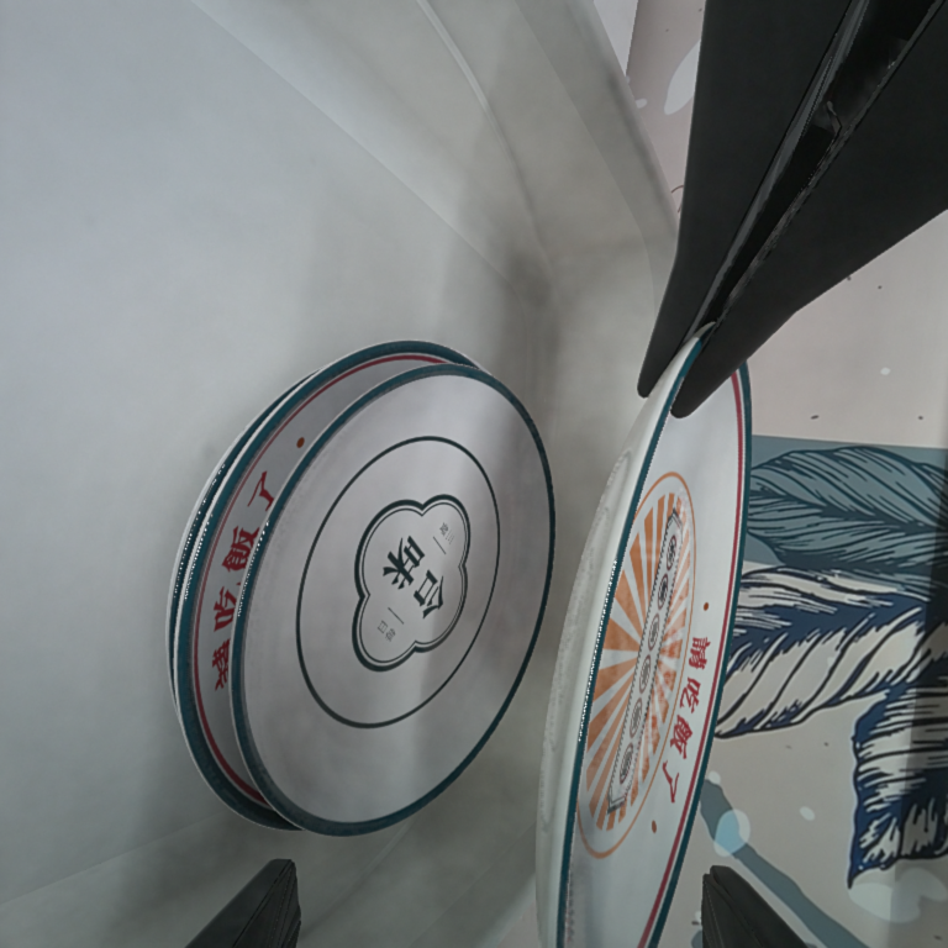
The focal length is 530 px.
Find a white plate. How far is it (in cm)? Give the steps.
Position in the image: (322, 701)
Opposite edges: (315, 832), (470, 366)
Size in pixels = √((470 - 315)² + (832 - 366)²) = 491 px
True size ≈ 17.0 cm
Depth = focal length · true size / size in pixels = 530 · 17.0 / 491 = 18.4 cm
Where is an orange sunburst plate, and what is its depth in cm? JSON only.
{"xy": [621, 799], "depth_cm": 15.3}
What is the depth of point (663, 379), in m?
0.098
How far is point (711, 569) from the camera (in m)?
0.211
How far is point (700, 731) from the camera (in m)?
0.207
